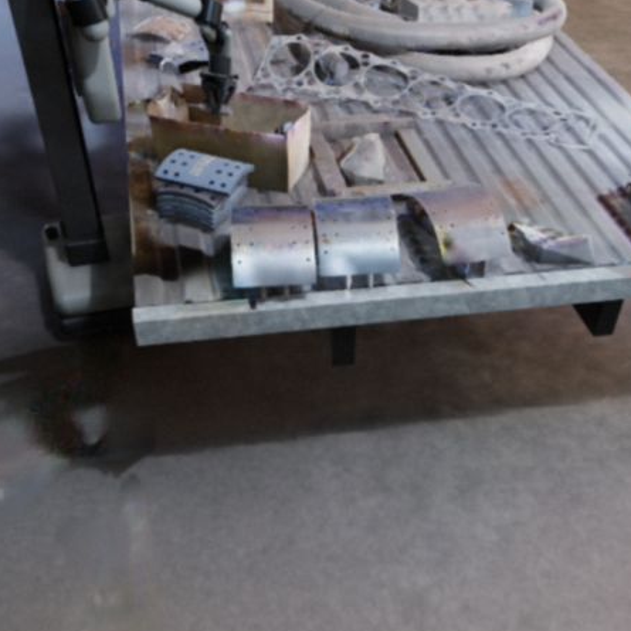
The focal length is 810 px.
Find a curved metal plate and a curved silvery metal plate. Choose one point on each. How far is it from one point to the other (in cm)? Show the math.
Curved metal plate: at (460, 206), depth ≈ 193.0 cm
Curved silvery metal plate: at (352, 253), depth ≈ 183.5 cm
Offset across the image ≈ 28.4 cm
Depth offset = 193.0 − 183.5 = 9.5 cm
Distance = √(offset across the image² + depth offset²) = √(28.4² + 9.5²) = 29.9 cm
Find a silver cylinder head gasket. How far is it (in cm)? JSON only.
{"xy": [414, 108], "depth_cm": 258.5}
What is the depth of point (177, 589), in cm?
201.0
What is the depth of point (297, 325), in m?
1.86
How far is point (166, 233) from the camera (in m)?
2.02
